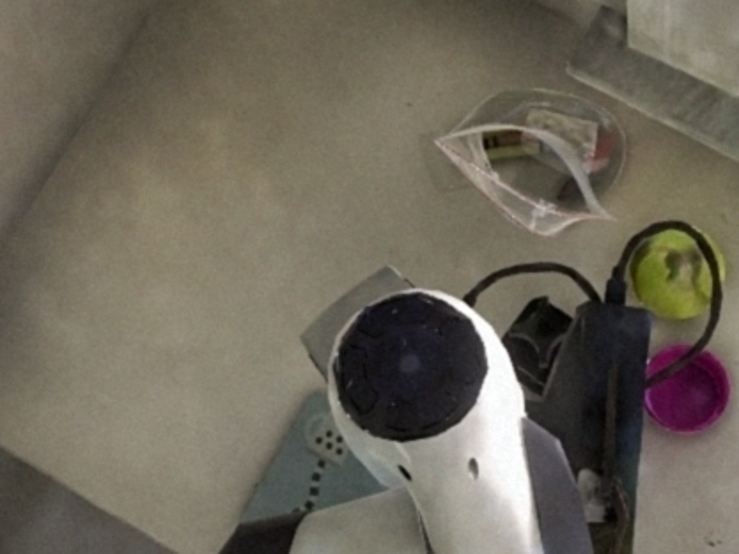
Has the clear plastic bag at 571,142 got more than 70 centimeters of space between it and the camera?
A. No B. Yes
B. Yes
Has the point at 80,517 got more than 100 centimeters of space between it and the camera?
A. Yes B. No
A. Yes
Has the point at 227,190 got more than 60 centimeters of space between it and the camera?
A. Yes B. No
A. Yes
